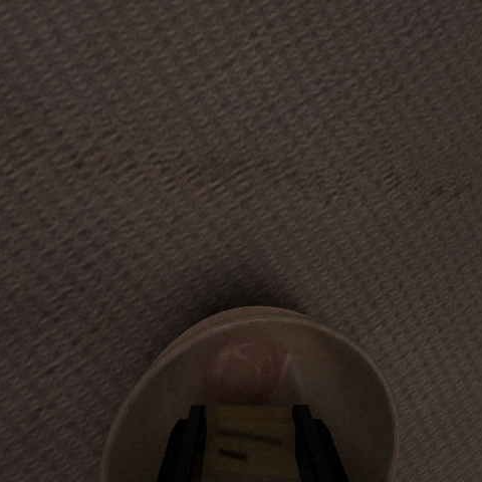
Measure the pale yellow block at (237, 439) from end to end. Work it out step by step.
Actual span ~ 4.3 cm
Edges: (206, 438), (295, 442)
Span in pixels = sqrt((295 - 206)**2 + (442 - 438)**2) = 89 px
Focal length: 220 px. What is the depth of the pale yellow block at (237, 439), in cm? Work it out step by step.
Depth = focal length * actual span / span in pixels = 220 * 4.3 / 89 = 10.6 cm
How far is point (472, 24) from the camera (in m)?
0.15
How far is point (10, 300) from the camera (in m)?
0.12
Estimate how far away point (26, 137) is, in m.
0.12
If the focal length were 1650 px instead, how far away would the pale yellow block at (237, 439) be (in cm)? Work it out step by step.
Depth = focal length * actual span / span in pixels = 1650 * 4.3 / 89 = 79.7 cm
